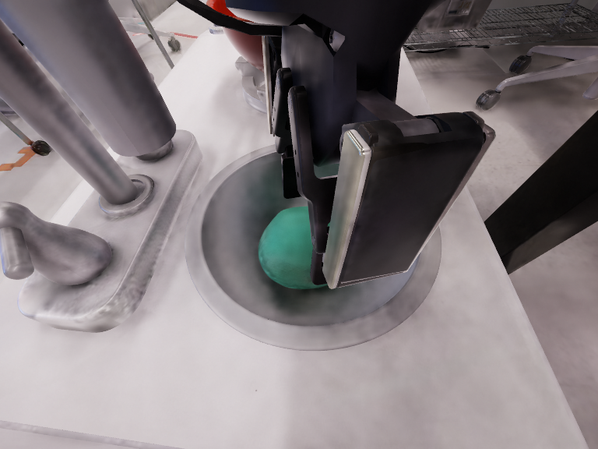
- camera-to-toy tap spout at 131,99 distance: 5.5 centimetres
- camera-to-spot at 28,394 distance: 10.6 centimetres
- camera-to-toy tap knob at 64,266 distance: 10.5 centimetres
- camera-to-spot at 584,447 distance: 9.8 centimetres
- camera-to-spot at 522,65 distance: 111.1 centimetres
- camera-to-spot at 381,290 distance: 16.3 centimetres
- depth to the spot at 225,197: 19.1 centimetres
